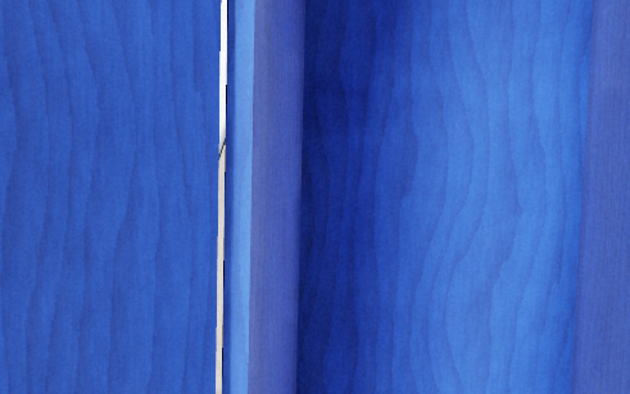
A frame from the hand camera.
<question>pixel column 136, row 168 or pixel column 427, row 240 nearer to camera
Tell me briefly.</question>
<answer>Pixel column 136, row 168 sits closer.</answer>
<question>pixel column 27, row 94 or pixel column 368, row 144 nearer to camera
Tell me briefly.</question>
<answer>Pixel column 27, row 94 sits closer.</answer>
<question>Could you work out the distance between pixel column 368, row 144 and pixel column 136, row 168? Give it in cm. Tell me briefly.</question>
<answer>Estimated: 9.4 cm.</answer>
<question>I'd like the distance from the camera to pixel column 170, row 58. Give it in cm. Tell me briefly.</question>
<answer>Looks like 15.6 cm.</answer>
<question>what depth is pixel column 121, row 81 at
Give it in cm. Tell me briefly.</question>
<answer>14.8 cm, roughly.</answer>
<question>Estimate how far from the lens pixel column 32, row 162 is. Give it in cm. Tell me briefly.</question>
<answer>Pixel column 32, row 162 sits about 13.7 cm away.</answer>
